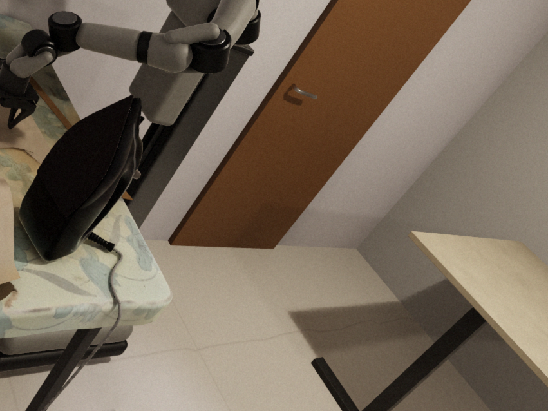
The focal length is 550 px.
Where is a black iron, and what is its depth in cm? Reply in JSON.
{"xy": [95, 161], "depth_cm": 89.6}
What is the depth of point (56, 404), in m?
1.779
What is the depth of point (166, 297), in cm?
105.4
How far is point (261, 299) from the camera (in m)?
2.878
